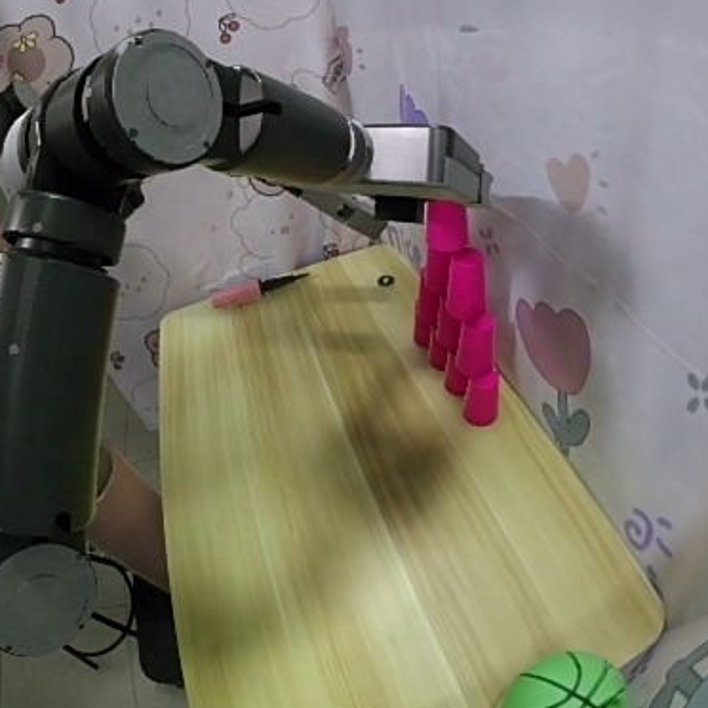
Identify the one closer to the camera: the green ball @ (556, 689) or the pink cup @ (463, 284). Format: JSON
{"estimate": "green ball"}
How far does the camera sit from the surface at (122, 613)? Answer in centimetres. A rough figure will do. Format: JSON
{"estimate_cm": 112}
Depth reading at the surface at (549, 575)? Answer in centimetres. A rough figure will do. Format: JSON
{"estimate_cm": 47}
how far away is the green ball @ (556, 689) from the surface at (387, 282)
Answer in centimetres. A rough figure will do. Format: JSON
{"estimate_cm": 81}
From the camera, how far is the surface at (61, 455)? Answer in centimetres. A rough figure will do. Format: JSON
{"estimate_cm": 14}
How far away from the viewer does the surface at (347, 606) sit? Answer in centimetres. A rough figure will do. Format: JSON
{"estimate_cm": 49}
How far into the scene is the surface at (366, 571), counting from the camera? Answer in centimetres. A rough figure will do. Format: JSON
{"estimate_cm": 52}
